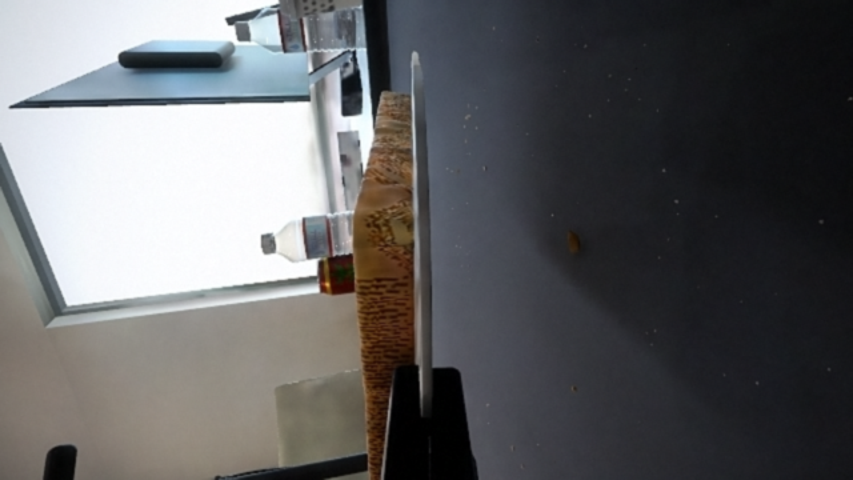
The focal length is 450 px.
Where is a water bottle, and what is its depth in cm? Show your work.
Position in the image: (301, 247)
Opposite edges: (305, 217), (312, 259)
Span in the image = √((312 − 305)² + (259 − 217)²) = 43 px
Physical span ≈ 6.1 cm
Distance = focal length × physical span / span in the image = 450 × 6.1 / 43 = 63.8 cm
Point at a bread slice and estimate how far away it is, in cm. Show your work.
Position in the image: (395, 300)
Opposite edges: (357, 316), (415, 316)
Span in the image = 415 − 357 = 58 px
Physical span ≈ 1.1 cm
Distance = focal length × physical span / span in the image = 450 × 1.1 / 58 = 8.5 cm
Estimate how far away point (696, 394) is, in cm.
10.8
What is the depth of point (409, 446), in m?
0.069
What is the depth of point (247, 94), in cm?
57.3
